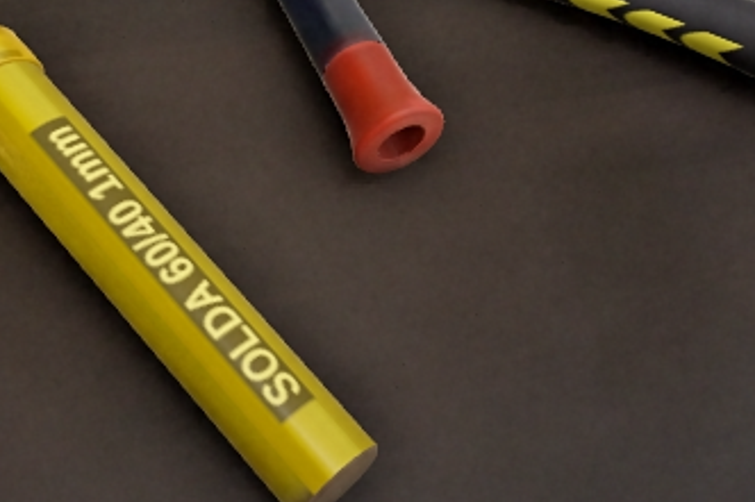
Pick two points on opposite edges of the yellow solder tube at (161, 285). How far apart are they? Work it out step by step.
Physical size: about 1.4 cm
Edges: (125, 317), (202, 252)
Size in the image = sqrt((202 - 125)^2 + (317 - 252)^2) = 101 px
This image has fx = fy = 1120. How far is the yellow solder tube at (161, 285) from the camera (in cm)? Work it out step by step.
Distance = focal length * physical size / size in the image = 1120 * 1.4 / 101 = 15.5 cm
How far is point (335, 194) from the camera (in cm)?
18.7
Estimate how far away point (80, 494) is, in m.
0.157
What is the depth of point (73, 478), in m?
0.158
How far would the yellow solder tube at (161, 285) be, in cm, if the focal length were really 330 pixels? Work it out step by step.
Distance = focal length * physical size / size in the image = 330 * 1.4 / 101 = 4.6 cm
